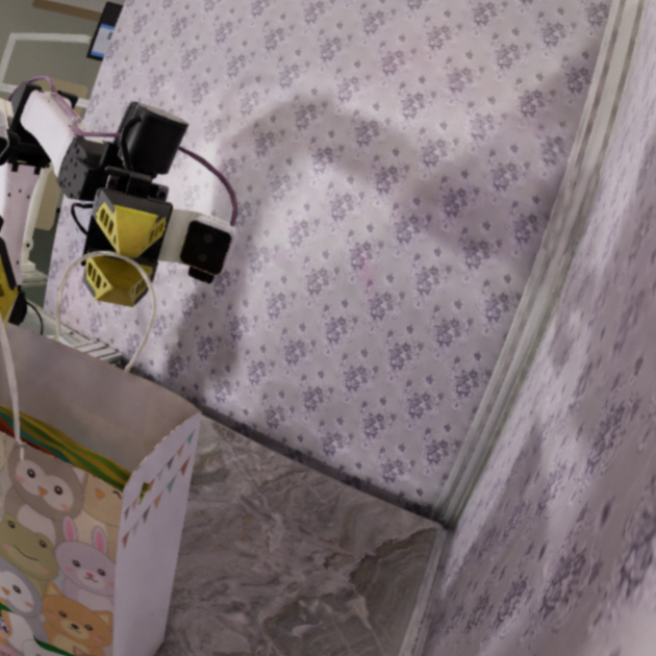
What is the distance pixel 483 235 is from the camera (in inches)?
29.18

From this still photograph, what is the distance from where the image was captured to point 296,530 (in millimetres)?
658

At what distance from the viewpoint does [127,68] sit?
3.053ft

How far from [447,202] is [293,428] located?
0.47 meters

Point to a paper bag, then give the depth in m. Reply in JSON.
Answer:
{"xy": [17, 516], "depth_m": 0.251}

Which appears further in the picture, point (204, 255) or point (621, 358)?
point (204, 255)

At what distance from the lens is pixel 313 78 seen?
800 millimetres

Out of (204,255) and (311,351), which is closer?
(204,255)

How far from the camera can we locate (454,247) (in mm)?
759

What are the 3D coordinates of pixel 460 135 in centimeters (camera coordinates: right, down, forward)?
(20.3, -29.9, 73.2)

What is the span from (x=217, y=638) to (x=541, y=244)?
66.0 centimetres

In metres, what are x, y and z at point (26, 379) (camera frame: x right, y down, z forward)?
(-0.252, 0.042, 0.373)

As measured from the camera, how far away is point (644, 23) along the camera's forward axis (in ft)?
1.82

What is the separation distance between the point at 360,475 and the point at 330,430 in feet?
0.32

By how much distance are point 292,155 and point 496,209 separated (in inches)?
13.85

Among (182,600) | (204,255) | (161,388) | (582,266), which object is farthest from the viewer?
(582,266)

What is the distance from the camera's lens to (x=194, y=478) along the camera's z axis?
700 mm

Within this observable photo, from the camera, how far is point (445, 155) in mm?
745
